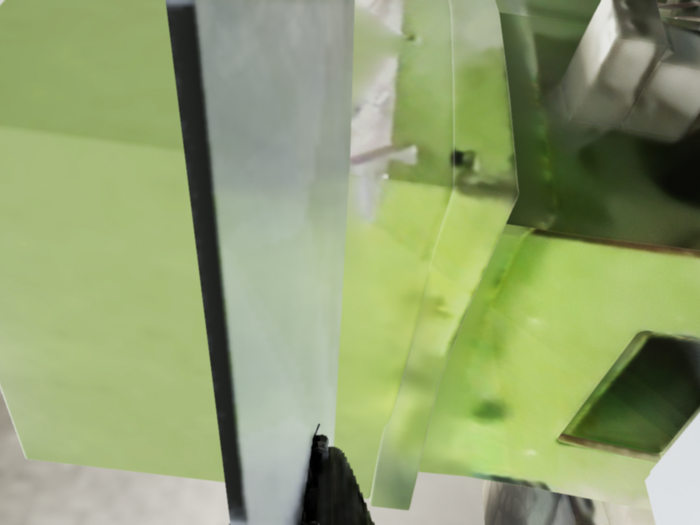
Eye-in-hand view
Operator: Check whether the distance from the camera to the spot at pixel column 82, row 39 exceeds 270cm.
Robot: no
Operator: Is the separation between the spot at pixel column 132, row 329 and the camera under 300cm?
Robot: yes
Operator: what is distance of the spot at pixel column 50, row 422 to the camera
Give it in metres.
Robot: roughly 1.457m
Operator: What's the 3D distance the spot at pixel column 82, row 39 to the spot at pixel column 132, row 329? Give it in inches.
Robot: roughly 18.6in
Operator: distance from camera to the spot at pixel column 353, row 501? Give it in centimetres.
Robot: roughly 8.0cm
